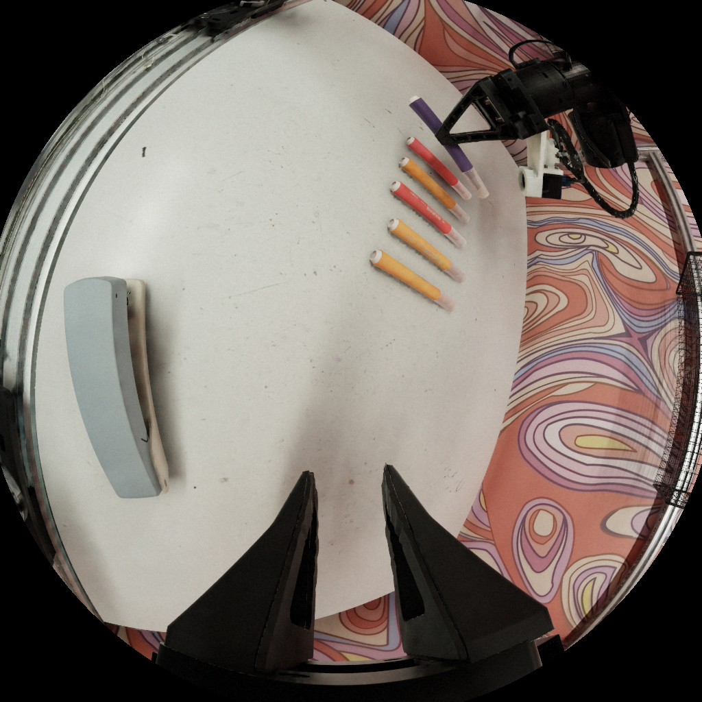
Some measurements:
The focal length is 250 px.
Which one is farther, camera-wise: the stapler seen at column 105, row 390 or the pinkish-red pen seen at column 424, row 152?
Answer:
The pinkish-red pen
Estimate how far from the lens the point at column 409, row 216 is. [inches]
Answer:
10.3 inches
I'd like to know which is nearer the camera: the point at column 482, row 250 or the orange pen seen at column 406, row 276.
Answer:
The orange pen seen at column 406, row 276
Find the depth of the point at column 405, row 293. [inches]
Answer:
10.5 inches
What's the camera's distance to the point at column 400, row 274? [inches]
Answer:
9.5 inches
